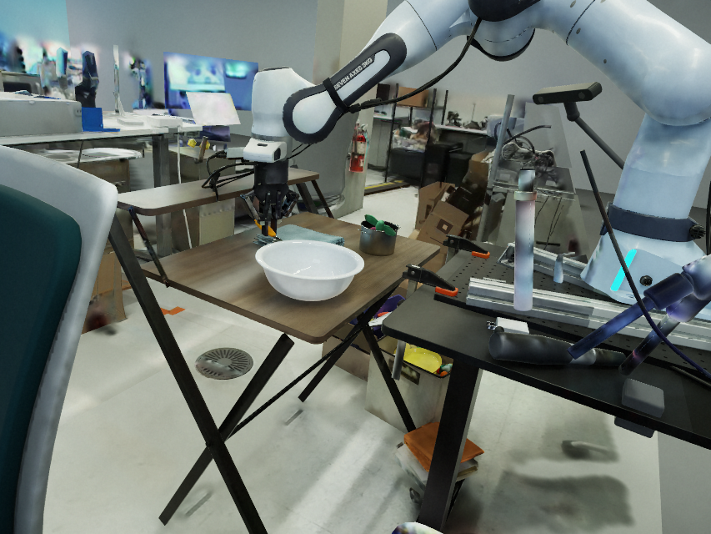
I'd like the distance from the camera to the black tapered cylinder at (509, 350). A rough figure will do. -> around 69 cm
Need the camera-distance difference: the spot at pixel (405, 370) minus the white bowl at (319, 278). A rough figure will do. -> around 72 cm
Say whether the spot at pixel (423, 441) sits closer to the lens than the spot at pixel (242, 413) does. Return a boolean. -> false
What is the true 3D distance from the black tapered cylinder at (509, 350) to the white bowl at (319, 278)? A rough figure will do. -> around 33 cm
